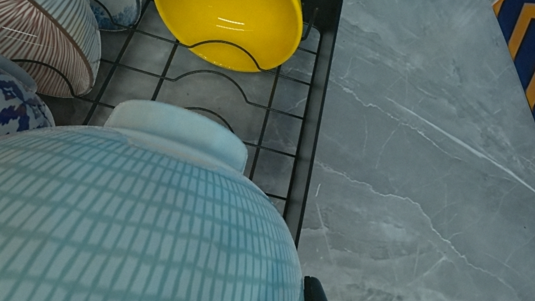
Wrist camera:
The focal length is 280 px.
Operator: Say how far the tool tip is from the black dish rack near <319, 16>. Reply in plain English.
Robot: 24.5 cm from the fingertips.
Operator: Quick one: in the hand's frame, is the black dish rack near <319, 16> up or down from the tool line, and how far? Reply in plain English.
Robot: It's 7.9 cm up.
